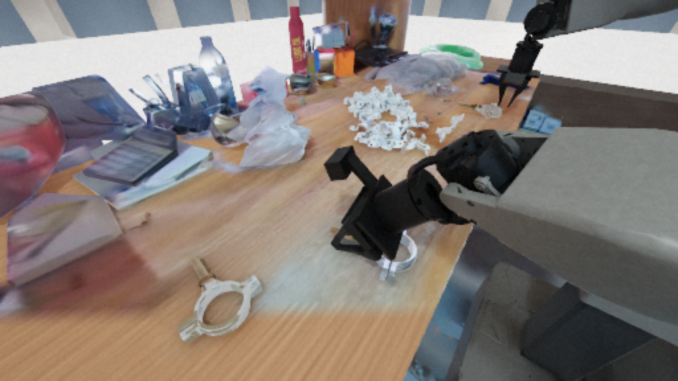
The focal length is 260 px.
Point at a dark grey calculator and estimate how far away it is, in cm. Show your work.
Location: (154, 143)
Opposite edges: (106, 181), (174, 131)
Span in the image = √((174 - 106)² + (181 - 131)²) = 84 px
Physical span ≈ 16.6 cm
Distance = focal length × physical span / span in the image = 260 × 16.6 / 84 = 51.4 cm
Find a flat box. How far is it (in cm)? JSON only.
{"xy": [33, 242], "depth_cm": 37.2}
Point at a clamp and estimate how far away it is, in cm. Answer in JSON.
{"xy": [245, 289], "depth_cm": 31.8}
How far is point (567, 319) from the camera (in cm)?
58.0
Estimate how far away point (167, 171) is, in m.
0.504
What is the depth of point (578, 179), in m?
0.170
